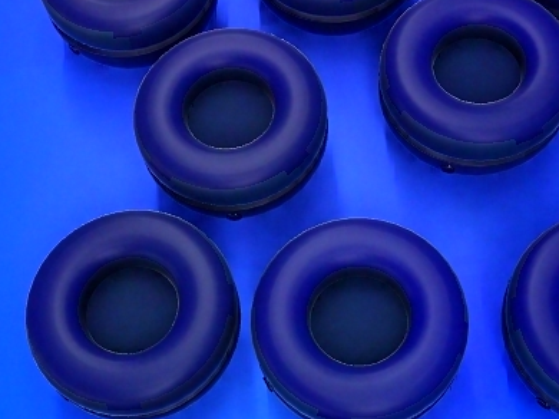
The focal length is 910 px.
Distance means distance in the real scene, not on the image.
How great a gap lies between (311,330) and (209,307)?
0.04 metres

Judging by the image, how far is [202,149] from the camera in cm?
36.3

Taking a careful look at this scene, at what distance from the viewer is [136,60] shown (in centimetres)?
40.9

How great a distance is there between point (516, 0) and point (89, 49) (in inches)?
7.33

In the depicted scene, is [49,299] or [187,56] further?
[187,56]

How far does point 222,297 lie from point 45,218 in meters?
0.11

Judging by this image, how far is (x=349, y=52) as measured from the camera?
43.0 cm

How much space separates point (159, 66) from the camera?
1.249 ft

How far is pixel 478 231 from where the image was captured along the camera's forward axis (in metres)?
0.39

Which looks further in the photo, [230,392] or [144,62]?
[144,62]

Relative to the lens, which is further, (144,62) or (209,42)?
(144,62)

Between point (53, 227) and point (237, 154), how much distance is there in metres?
0.10

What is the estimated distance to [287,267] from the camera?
0.34 m

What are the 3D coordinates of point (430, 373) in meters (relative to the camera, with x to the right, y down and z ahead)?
(0.053, 0.058, 0.317)

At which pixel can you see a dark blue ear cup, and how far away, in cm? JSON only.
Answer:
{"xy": [270, 125], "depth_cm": 36.8}

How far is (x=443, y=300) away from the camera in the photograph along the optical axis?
12.91 inches

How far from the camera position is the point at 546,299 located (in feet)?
1.07

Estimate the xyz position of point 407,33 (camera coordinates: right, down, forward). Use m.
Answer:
(0.053, -0.072, 0.378)
